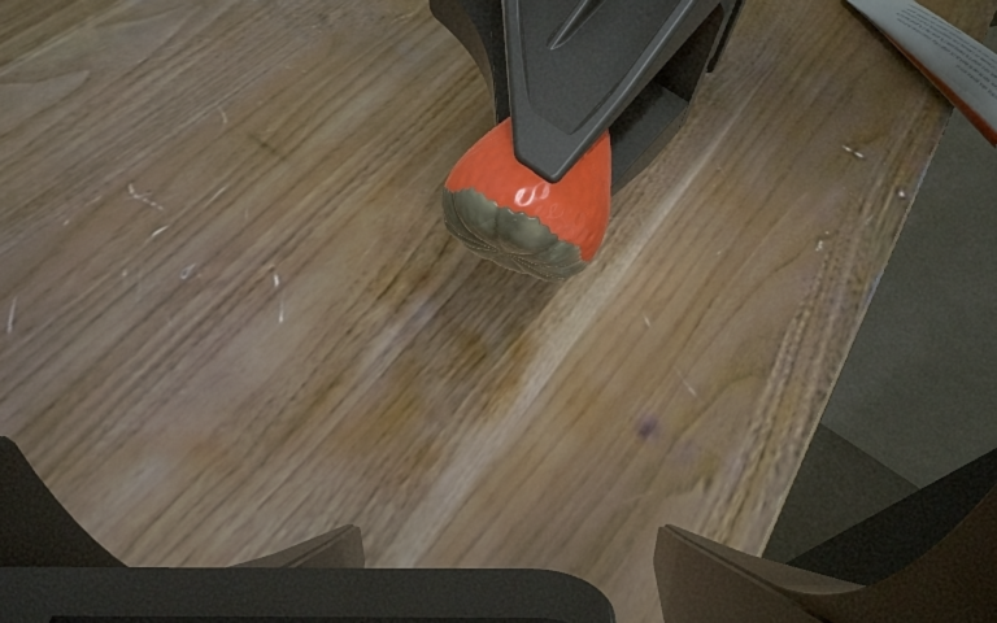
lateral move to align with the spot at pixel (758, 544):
right 9.9 cm
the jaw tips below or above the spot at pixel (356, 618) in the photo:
above
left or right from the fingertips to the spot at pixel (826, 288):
right
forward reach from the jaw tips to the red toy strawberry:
5.9 cm
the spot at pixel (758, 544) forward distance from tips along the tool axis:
9.8 cm
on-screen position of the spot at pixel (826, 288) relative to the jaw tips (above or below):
above
